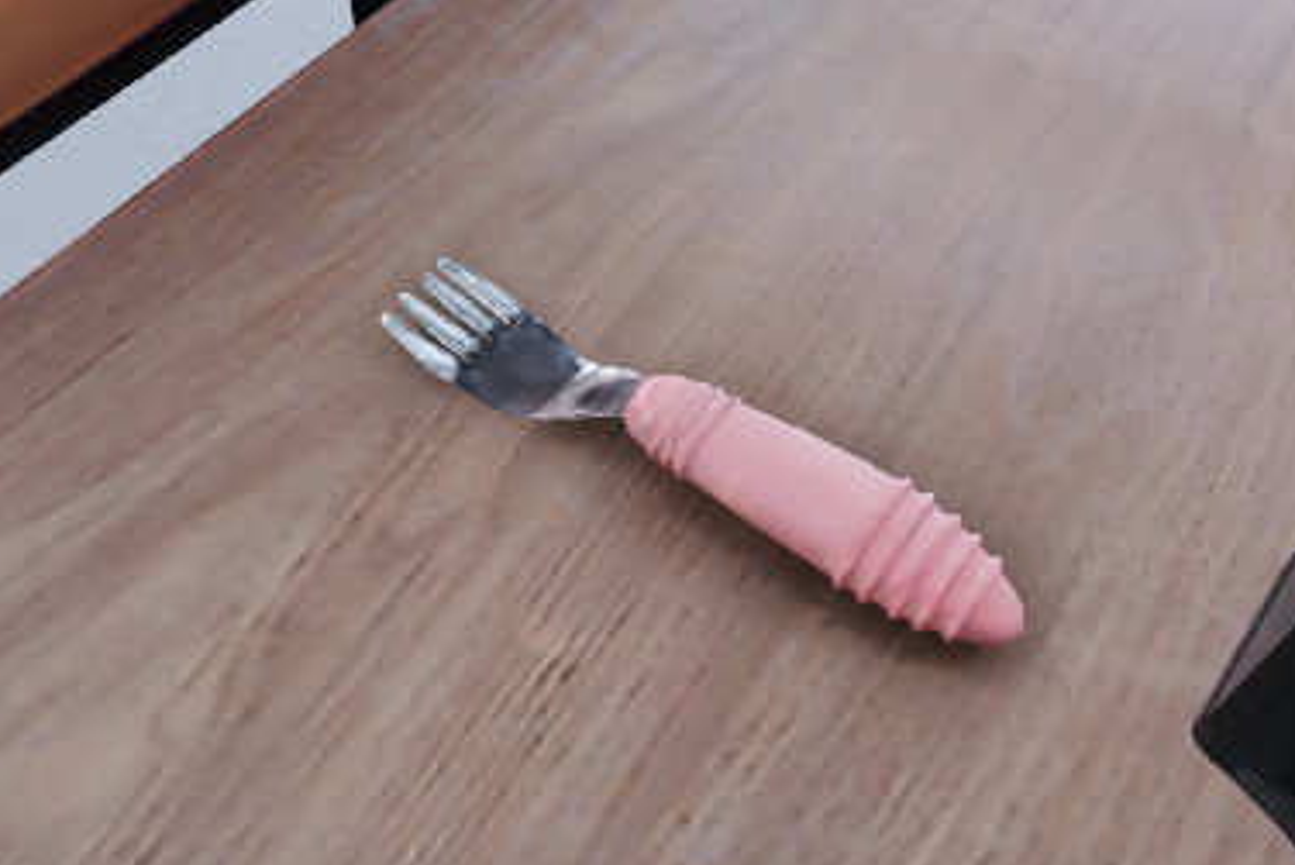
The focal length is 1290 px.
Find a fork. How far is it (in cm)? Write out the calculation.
Pixel: (673, 425)
Opposite edges: (458, 315), (1022, 614)
Size in the image = √((1022 - 458)² + (614 - 315)²) = 638 px
Physical size ≈ 12.2 cm
Depth = focal length × physical size / size in the image = 1290 × 12.2 / 638 = 24.7 cm
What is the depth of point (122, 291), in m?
0.280
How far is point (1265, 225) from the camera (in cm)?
28.6
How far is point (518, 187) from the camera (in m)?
0.298
